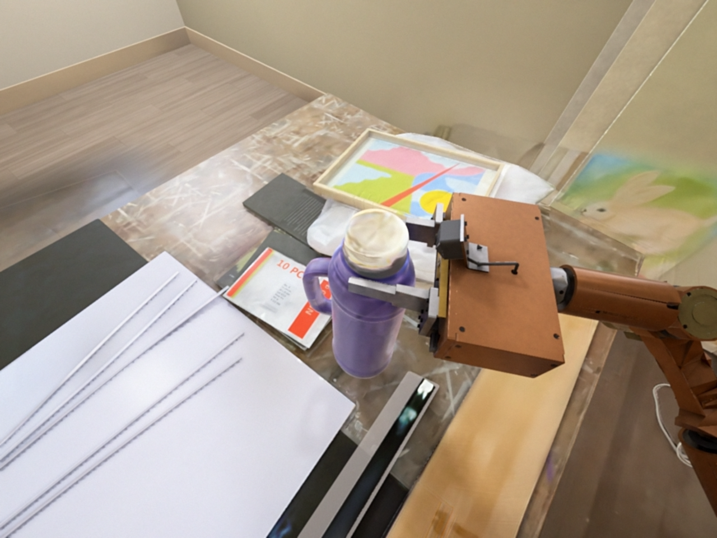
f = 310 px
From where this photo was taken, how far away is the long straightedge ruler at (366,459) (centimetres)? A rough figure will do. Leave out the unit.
47
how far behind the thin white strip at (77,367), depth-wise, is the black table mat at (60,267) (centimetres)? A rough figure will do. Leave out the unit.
11
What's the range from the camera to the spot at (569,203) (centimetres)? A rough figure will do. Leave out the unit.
137
